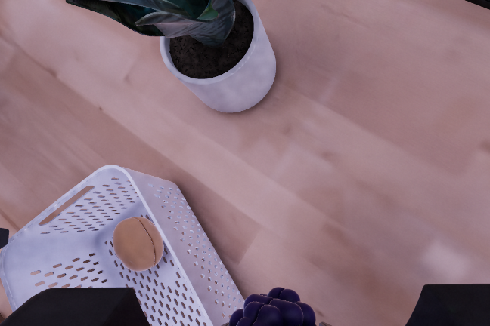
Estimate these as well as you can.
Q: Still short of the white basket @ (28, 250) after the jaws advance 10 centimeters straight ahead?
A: No.
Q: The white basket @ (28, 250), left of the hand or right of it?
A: Left.
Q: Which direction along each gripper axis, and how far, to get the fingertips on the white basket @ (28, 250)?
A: 22.7 centimeters to the left, 1.1 centimeters down, 8.6 centimeters forward.
